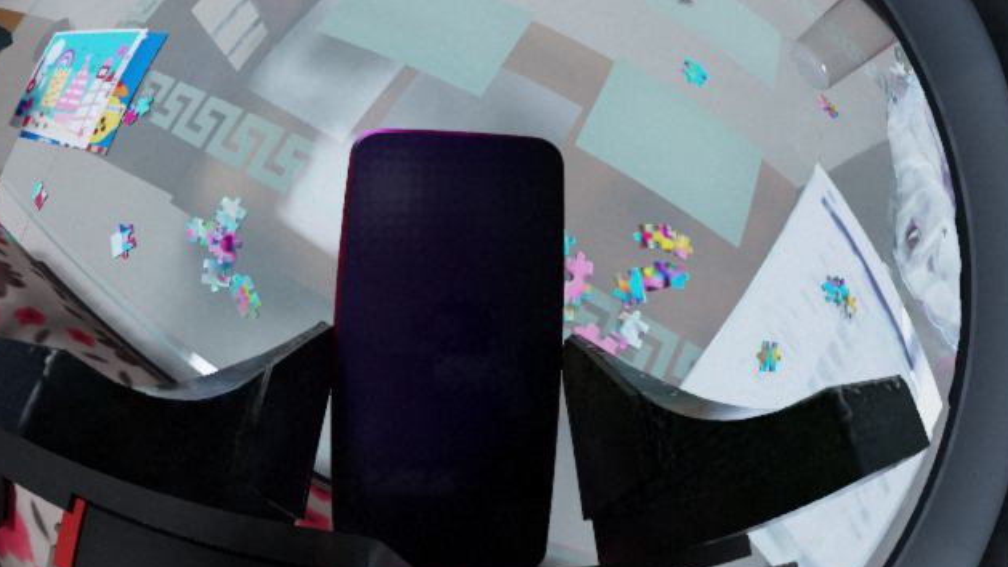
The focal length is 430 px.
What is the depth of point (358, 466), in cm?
13.7
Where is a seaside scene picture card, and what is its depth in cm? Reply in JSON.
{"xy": [45, 103], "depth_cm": 21.3}
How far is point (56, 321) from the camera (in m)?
0.32
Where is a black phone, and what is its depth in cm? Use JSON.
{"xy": [422, 223], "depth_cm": 14.8}
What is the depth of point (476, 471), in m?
0.14
